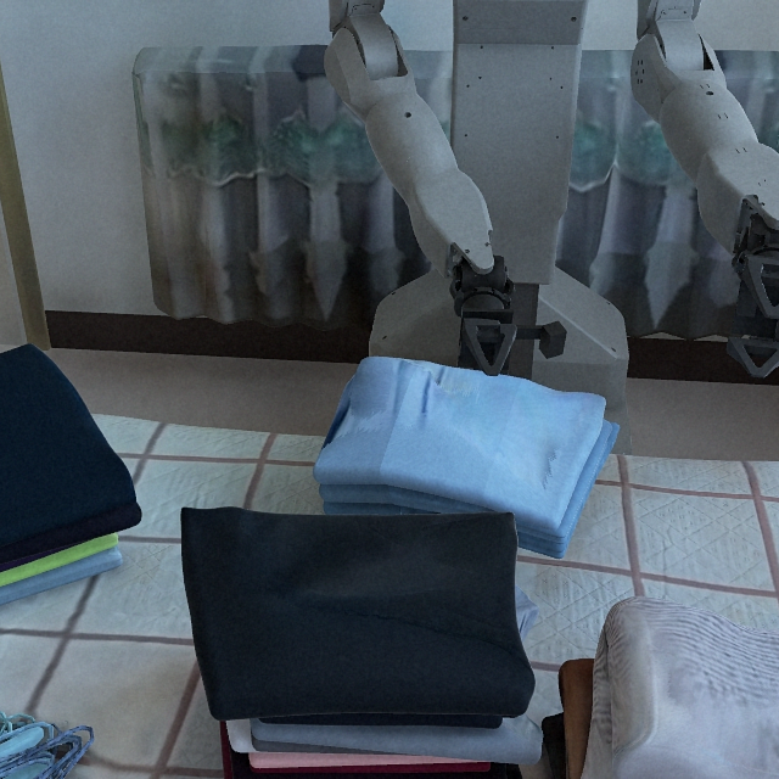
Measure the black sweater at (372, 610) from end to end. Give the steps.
Physical size ~ 29.8 cm
Endpoints: (189, 613), (516, 608)
Apparent size = sqrt((516 - 189)**2 + (613 - 608)**2) = 327 px
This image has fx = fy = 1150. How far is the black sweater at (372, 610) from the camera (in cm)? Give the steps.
Distance from the camera = focal length * physical size / apparent size = 1150 * 29.8 / 327 = 104.8 cm
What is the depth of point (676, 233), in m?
2.384
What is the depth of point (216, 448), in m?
1.636
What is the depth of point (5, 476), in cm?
137.4
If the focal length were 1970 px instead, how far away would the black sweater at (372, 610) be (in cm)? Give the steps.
Distance from the camera = focal length * physical size / apparent size = 1970 * 29.8 / 327 = 179.5 cm
